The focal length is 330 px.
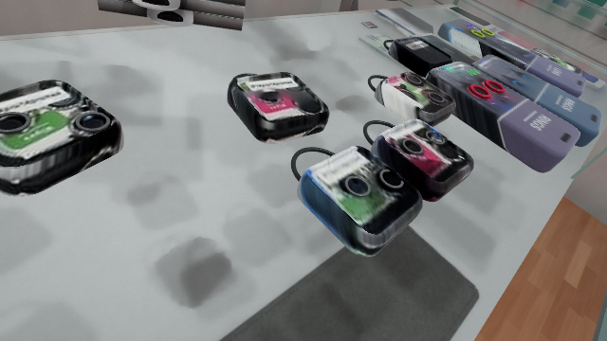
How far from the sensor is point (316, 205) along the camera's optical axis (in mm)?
138

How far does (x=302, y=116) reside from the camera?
170 millimetres

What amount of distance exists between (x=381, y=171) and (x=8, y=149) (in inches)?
5.75

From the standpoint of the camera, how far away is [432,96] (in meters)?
0.23

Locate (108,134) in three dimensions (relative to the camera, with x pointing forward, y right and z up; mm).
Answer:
(130, -77, 14)

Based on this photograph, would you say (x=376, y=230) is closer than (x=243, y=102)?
Yes

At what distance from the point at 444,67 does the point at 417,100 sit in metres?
0.06

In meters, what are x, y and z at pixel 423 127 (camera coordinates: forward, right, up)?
(0.197, 0.072, 0.026)

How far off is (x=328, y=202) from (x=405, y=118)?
11.0 cm

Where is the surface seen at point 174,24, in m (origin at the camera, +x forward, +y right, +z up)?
(0.214, -0.084, 0.095)

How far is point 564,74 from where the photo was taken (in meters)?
0.34

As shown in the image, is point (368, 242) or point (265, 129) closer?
point (368, 242)

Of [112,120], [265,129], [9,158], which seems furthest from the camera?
[265,129]

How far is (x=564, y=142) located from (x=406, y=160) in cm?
13.0

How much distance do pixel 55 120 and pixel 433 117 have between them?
19.7cm

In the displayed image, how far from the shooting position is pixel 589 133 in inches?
9.76

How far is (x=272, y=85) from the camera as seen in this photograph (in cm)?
18.7

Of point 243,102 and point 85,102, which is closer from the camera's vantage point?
point 85,102

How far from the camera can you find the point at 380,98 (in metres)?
0.22

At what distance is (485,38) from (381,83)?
0.711 feet

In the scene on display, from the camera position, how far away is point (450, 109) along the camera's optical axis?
223mm

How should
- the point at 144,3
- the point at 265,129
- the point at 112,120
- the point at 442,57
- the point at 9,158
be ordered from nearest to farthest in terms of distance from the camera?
the point at 9,158, the point at 112,120, the point at 265,129, the point at 144,3, the point at 442,57

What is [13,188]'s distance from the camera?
110 millimetres
